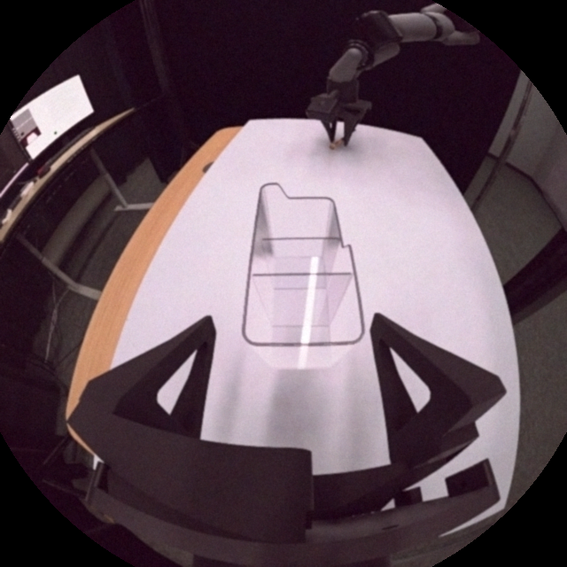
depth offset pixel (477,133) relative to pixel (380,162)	43.5 cm
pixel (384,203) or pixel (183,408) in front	pixel (183,408)
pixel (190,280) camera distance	24.1 cm
